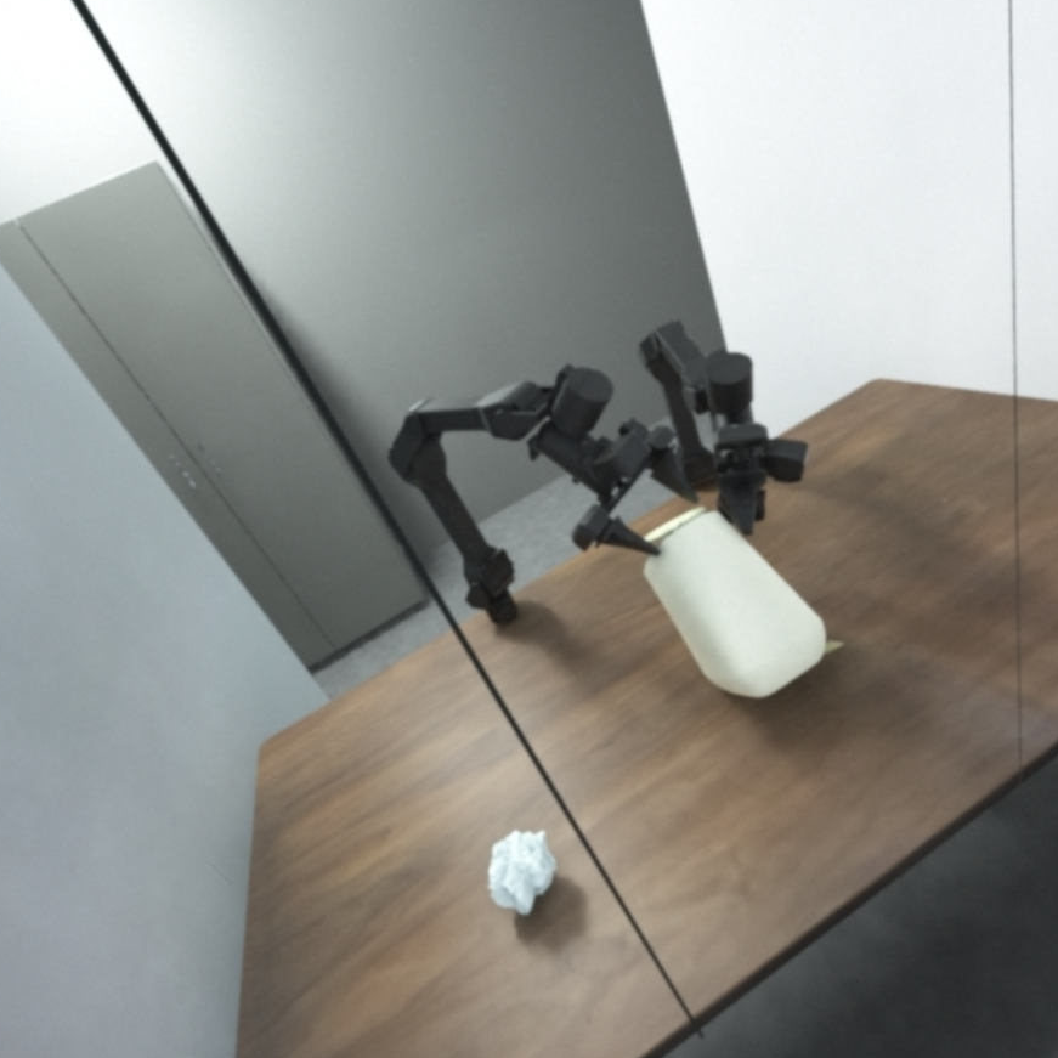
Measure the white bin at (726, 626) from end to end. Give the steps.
Physical span ~ 22.9 cm
Endpoints: (655, 530), (792, 679)
Span in the image = sqrt((792 - 655)**2 + (679 - 530)**2) = 202 px
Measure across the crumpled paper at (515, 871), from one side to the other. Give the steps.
Physical span ~ 6.7 cm
Endpoints: (489, 870), (552, 874)
Span in the image = sqrt((552 - 489)**2 + (874 - 870)**2) = 63 px
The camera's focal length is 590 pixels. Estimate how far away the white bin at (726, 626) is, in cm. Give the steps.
Distance from the camera = focal length * physical span / span in the image = 590 * 22.9 / 202 = 66.9 cm
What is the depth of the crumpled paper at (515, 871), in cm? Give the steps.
Distance from the camera = focal length * physical span / span in the image = 590 * 6.7 / 63 = 62.7 cm
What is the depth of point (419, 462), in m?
0.930
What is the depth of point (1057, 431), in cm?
92.9
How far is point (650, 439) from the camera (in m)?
0.751
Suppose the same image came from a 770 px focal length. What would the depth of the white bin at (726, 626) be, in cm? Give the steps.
Distance from the camera = focal length * physical span / span in the image = 770 * 22.9 / 202 = 87.3 cm
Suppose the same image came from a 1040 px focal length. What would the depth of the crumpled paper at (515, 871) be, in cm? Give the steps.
Distance from the camera = focal length * physical span / span in the image = 1040 * 6.7 / 63 = 110.6 cm
